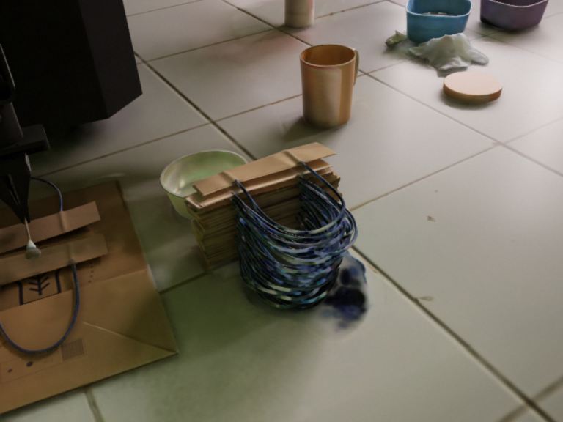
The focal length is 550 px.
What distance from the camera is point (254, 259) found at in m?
0.576

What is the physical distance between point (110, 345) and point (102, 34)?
17.85 inches

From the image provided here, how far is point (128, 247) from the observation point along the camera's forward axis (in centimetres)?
63.7

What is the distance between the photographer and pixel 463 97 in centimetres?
88.5

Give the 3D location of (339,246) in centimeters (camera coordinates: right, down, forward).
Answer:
(5.6, 3.4, 53.3)

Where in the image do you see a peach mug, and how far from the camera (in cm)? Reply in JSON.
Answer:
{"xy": [323, 99], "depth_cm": 81.3}

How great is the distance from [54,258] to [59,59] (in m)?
0.288

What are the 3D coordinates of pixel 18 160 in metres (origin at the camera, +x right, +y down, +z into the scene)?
(-0.285, -0.054, 0.601)

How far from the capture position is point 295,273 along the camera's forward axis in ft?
1.713

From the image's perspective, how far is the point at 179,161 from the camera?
2.322 feet

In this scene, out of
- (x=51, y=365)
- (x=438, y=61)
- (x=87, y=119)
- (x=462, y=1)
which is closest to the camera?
(x=51, y=365)

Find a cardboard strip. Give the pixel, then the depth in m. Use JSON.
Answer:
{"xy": [85, 211], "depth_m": 0.683}

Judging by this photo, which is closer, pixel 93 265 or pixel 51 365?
pixel 51 365

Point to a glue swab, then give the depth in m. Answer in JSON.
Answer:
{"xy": [33, 253], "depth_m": 0.593}

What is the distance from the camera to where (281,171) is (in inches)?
23.69

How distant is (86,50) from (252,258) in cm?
39.4

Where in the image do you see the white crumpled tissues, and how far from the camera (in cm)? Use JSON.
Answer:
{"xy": [446, 53], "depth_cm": 100.6}

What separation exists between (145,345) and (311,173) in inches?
9.96

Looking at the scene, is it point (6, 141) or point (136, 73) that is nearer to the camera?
point (6, 141)

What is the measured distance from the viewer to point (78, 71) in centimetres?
76.3

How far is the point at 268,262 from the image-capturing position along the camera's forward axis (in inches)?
21.02
